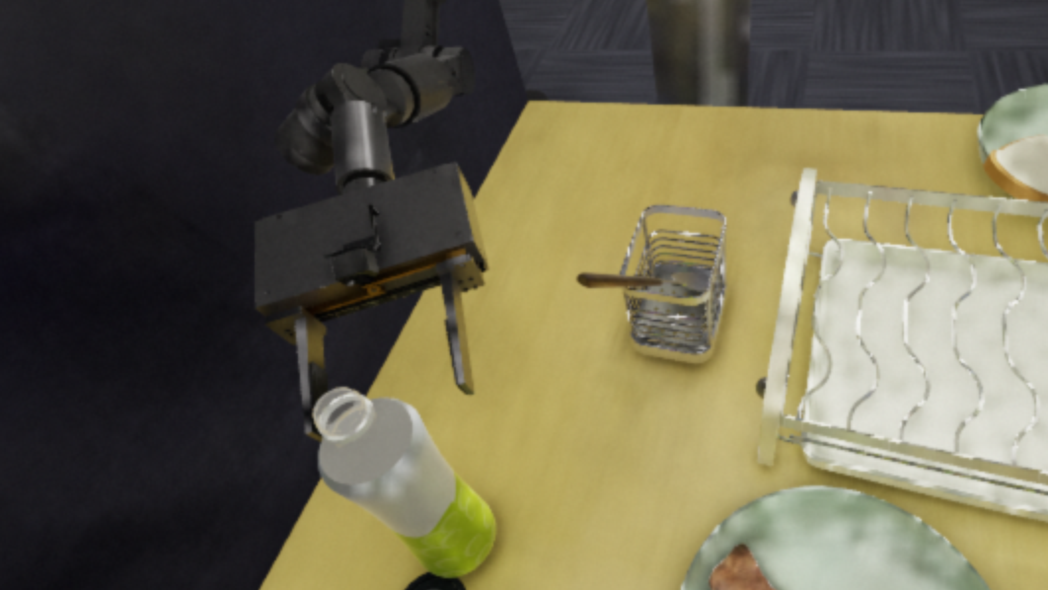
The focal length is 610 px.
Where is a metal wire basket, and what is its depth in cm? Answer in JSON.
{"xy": [685, 312], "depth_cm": 58.5}
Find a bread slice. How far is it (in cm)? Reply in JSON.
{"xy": [1033, 174], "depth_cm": 59.1}
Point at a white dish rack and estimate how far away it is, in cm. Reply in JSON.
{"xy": [782, 358], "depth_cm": 42.2}
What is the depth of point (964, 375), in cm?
50.6
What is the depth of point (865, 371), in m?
0.52
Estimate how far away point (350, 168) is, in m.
0.50
